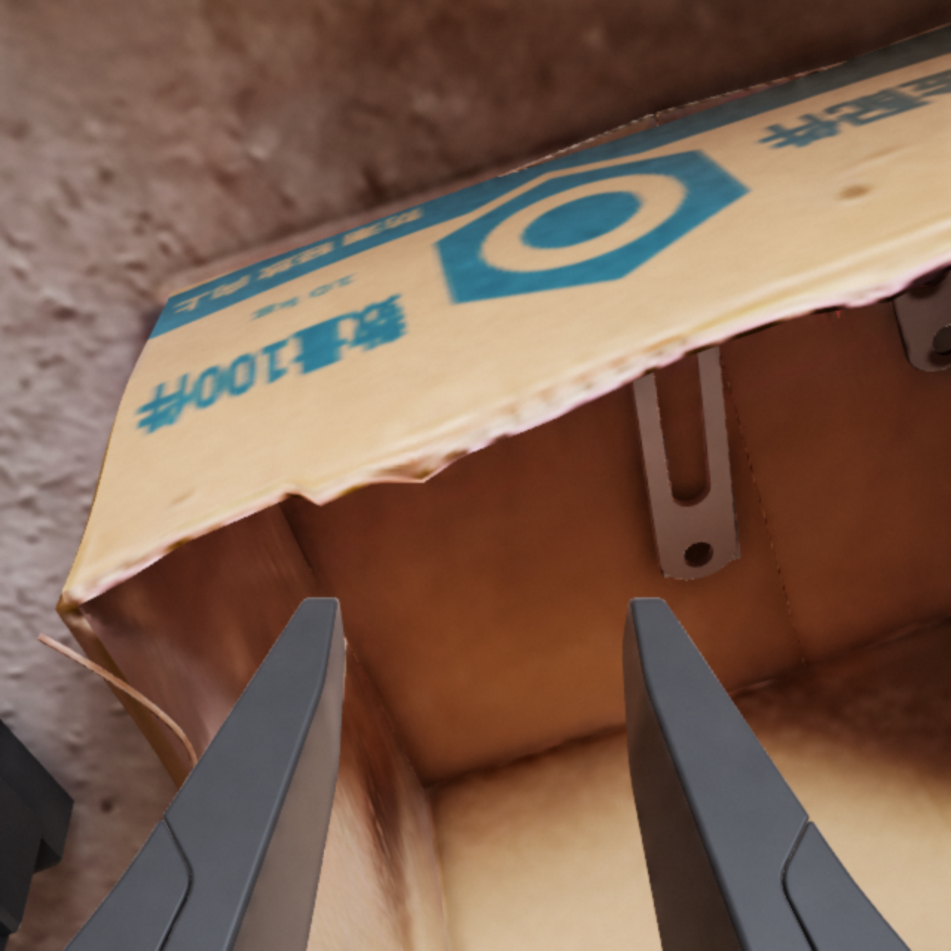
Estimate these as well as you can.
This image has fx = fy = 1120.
<question>is the gripper right of pixel <204, 323>
Yes or no?</question>
<answer>Yes</answer>
<question>Tell me the sideways offset of the forked plate @ <715, 504> relative to the end effector.</question>
<answer>Right by 74 millimeters</answer>
<question>Pixel <311, 205> sideways from the fingers: how far?</question>
<answer>Left by 44 millimeters</answer>
<question>how far are the fingertips from pixel <6, 571>?</question>
<answer>250 millimeters</answer>
<question>how far forward along the approach axis is the forked plate @ <715, 504> relative to the finger tips</question>
<answer>160 millimeters</answer>
<question>After a 90 millimeters push forward along its pointing axis, is the end effector still shy of pixel <311, 205>? Yes or no?</question>
<answer>Yes</answer>
